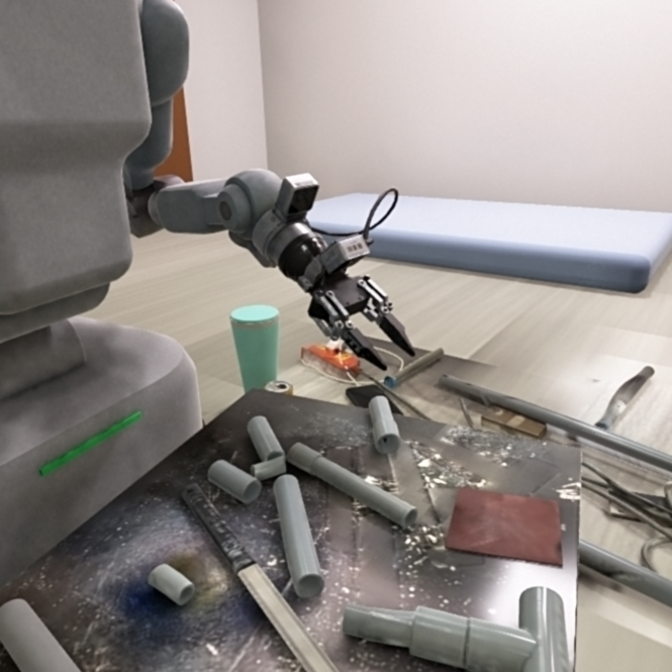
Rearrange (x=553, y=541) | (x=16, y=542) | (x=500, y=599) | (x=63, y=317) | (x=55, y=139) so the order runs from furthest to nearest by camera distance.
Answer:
(x=63, y=317), (x=16, y=542), (x=55, y=139), (x=553, y=541), (x=500, y=599)

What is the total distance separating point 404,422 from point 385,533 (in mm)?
210

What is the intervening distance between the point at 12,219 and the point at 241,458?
0.36 m

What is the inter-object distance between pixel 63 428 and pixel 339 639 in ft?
1.51

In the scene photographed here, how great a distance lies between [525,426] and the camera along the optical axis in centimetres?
114.0

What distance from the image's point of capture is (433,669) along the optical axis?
41.6cm

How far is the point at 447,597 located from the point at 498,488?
0.17 meters

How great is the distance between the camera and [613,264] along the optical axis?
197.1cm

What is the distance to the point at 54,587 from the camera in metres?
0.49

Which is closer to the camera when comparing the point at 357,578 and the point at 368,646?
the point at 368,646

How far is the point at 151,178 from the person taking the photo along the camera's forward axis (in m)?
0.98

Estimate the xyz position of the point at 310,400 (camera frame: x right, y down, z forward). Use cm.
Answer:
(-3.6, 9.1, 80.3)

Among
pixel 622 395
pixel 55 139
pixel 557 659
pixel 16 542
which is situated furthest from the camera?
pixel 622 395

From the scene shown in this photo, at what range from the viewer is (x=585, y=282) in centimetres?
204.7

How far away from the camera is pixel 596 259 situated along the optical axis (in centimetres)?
200.1

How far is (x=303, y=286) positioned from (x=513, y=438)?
31.8 cm

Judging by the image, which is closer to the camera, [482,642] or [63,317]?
[482,642]

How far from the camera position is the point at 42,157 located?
22.83 inches

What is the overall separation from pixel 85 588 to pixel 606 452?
91.2 cm

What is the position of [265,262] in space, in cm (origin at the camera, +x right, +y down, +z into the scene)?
(-9.6, -10.1, 76.8)

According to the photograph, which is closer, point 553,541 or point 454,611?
point 454,611

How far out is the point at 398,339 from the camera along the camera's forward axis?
676 millimetres

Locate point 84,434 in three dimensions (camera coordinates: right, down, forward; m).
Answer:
(-0.328, 0.127, 0.740)
